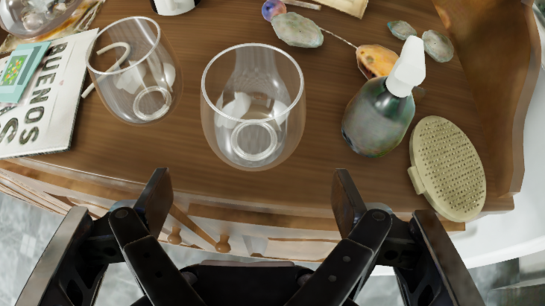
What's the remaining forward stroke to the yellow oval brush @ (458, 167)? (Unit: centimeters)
Close to 6.8 cm.
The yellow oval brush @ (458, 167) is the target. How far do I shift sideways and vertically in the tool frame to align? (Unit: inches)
To line the gripper up with the yellow oval brush @ (458, 167) in its own frame, it should move 8.2 in to the right and 1.8 in down.
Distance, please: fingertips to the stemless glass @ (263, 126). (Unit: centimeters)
That's about 3.2 cm.
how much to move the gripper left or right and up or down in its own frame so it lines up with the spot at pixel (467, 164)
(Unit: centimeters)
To line the gripper up with the spot at pixel (467, 164) in its own frame, it should move 22.3 cm to the right and 4.5 cm down.
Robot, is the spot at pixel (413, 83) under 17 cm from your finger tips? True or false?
True.
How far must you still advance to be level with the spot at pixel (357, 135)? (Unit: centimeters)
Roughly 8.6 cm ahead of the tips.
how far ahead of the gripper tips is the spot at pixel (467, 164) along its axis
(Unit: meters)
It's 0.071 m.
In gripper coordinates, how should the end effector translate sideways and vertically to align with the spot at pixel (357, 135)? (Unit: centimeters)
Aligning the claw with the spot at pixel (357, 135) in the tool frame takes 9.2 cm to the right and 1.7 cm down.
